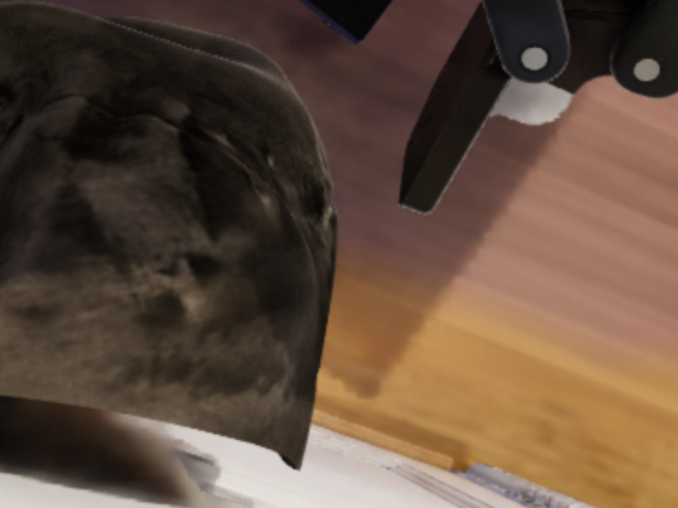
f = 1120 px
Depth estimate for the brown hat at x=196, y=265, please.
(a) 9 in
(b) 19 in
(c) 38 in
(d) 78 in
Answer: a
Give the depth of the point at x=352, y=168 relative to the camera.
(a) 114 in
(b) 13 in
(c) 27 in
(d) 55 in
Answer: d
Depth reading at the point at x=562, y=102?
(a) 5 in
(b) 8 in
Answer: b
Determine the additional camera distance of the point at x=133, y=455 over the point at x=179, y=245. A rough figure will do.
Answer: 5 in
How far off is the point at x=419, y=223 from whoever took this picture?
(a) 56 in
(b) 505 in
(c) 116 in
(d) 242 in
Answer: a
Tell me if the point at x=371, y=212 is beyond 100 in from the camera.
(a) Yes
(b) No
Answer: b
distance camera the point at x=662, y=404
(a) 58 in
(b) 83 in
(c) 119 in
(d) 172 in
Answer: a
